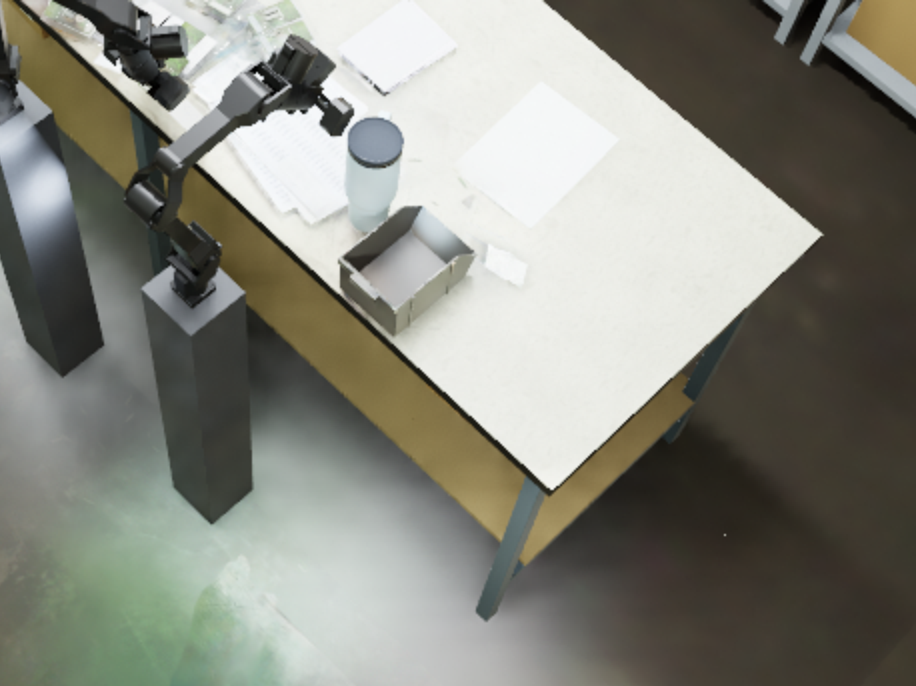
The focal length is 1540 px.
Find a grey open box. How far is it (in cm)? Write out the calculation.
Location: (413, 237)
Edges: (361, 307), (443, 225)
Apparent size = √((443 - 361)² + (307 - 225)²) = 116 px
Actual size ≈ 23.5 cm
Depth = focal length × actual size / apparent size = 1540 × 23.5 / 116 = 312.0 cm
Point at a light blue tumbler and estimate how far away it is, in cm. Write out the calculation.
Location: (371, 189)
Edges: (344, 186), (395, 192)
Apparent size = √((395 - 344)² + (192 - 186)²) = 51 px
Actual size ≈ 9.7 cm
Depth = focal length × actual size / apparent size = 1540 × 9.7 / 51 = 292.9 cm
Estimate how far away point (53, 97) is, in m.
3.947
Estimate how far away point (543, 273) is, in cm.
303.0
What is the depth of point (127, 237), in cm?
411.1
